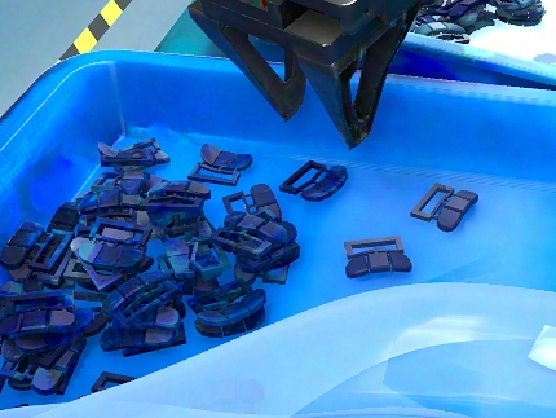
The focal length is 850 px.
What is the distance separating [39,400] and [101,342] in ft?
0.105

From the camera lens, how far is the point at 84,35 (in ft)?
6.863

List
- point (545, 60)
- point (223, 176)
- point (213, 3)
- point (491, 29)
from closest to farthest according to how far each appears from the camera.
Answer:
point (213, 3), point (223, 176), point (545, 60), point (491, 29)

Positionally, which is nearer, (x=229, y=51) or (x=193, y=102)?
(x=229, y=51)

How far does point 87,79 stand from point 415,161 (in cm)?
17.5

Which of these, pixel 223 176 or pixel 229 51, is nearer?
pixel 229 51

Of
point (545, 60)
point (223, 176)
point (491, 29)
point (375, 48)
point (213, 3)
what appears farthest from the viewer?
point (491, 29)

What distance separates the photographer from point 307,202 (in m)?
0.410

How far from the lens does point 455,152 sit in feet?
1.351

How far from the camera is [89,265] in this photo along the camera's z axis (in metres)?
0.366

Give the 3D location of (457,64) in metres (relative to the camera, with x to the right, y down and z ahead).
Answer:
(0.096, -0.077, 0.452)

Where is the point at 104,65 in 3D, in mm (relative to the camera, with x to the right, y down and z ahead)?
(-91, -75, 452)

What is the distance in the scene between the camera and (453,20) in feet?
1.650

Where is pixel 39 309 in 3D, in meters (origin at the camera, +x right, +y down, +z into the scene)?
(-0.094, 0.040, 0.342)

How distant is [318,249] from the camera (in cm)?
38.4

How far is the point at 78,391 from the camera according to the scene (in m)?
0.335

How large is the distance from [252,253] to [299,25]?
0.310ft

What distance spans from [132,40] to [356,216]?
68.78 inches

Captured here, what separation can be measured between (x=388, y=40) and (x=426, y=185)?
0.082 m

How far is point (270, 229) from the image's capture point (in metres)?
0.365

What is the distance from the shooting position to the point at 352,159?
16.89 inches

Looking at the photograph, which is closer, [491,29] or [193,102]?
[193,102]

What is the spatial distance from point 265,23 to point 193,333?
12.8 centimetres
